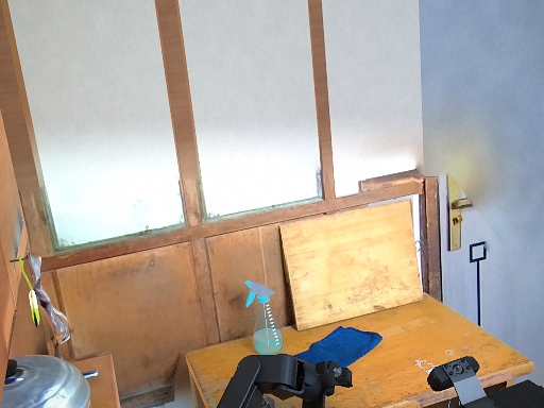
<question>Estimate how far from the lens the clear spray bottle near (268, 323) is. Use metres. Answer in JSON.</question>
<answer>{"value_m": 1.59}</answer>
<question>The spot at pixel (9, 253) or the spot at pixel (317, 219), which one's closer? Answer in JSON.</question>
<answer>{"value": "spot at pixel (9, 253)"}</answer>
<question>Say how far the clear spray bottle near (268, 323) is from the large wooden board near (343, 251). Use metres. Answer in JSON.</question>
<answer>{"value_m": 0.31}</answer>
<question>quick q: the large wooden board near (343, 251) under 0.9 metres from the cam? Answer in JSON.</question>
<answer>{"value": false}</answer>
<question>Depth estimate for the spot at pixel (315, 276), please. Use metres. Answer in JSON.</question>
<answer>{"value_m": 1.72}</answer>
